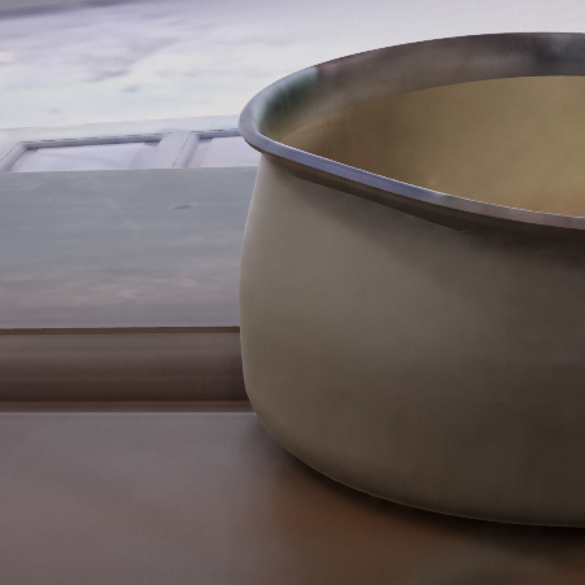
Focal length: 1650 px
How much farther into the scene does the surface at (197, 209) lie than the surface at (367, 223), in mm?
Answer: Approximately 221 mm
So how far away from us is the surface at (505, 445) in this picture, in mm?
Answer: Approximately 277 mm
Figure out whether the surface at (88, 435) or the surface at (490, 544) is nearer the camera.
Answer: The surface at (490, 544)
